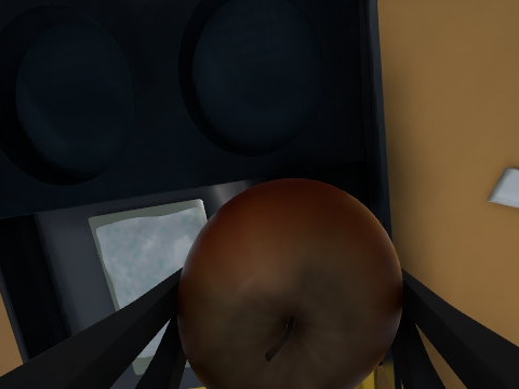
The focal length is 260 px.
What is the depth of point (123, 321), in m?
0.065
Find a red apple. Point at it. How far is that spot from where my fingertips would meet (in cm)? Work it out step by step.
Where the fingertips would meet: pixel (293, 271), depth ≈ 10.9 cm
Red apple: pixel (276, 316), depth ≈ 7.4 cm
Forward = object depth - fingertip depth = 7.4 - 10.9 = -3.5 cm
Right of the fingertips ≈ -0.4 cm
Down from the fingertips ≈ 0.2 cm
Straight-line distance = √(forward² + right² + down²) = √((-3.5)² + (-0.4)² + 0.2²) = 3.5 cm
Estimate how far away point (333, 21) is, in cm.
12.3
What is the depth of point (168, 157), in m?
0.129
